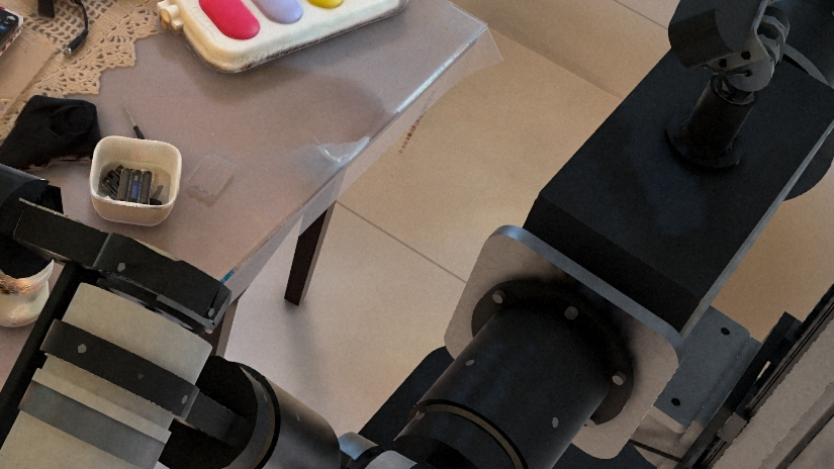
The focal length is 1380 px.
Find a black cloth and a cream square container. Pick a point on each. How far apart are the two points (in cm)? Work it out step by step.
Black cloth: pixel (73, 123), depth ≈ 139.6 cm
Cream square container: pixel (143, 152), depth ≈ 137.8 cm
Gap in the image plane ≈ 7.8 cm
Depth gap = 139.6 − 137.8 = 1.8 cm
Total distance = √(gap in the image plane² + depth gap²) = √(7.8² + 1.8²) = 8.0 cm
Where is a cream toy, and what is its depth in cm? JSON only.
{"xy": [296, 11], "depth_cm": 153.1}
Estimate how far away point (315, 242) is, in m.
2.172
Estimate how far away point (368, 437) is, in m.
1.794
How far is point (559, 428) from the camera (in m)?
1.121
